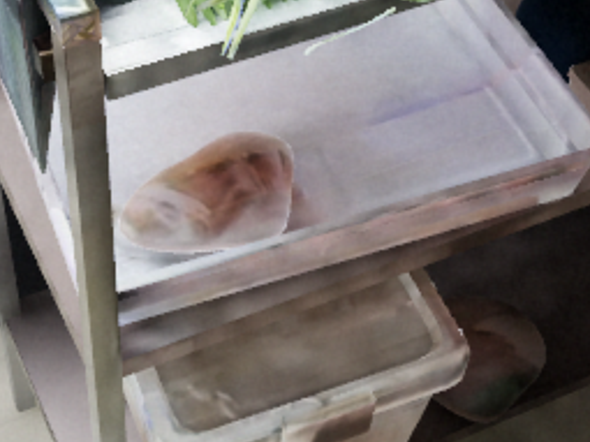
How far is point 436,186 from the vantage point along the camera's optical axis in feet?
3.996

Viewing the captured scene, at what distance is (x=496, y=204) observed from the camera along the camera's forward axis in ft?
3.885

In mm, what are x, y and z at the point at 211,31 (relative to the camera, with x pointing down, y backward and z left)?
(-127, -848, 56)

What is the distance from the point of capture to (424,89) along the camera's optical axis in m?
1.302

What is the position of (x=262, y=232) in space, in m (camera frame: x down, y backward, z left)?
(0.010, -1.126, 0.029)

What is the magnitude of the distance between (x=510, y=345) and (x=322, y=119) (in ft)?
1.322

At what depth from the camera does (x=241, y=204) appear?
1119 millimetres

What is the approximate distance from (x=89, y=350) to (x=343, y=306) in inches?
12.40

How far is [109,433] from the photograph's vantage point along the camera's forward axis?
3.755ft

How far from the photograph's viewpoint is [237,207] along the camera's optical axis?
1118 millimetres

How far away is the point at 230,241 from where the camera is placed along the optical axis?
3.687 feet

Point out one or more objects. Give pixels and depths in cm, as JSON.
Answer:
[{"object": "bag", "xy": [223, 197], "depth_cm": 111.9}]

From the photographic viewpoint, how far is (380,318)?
49.93 inches

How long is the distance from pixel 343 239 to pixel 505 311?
0.467 metres
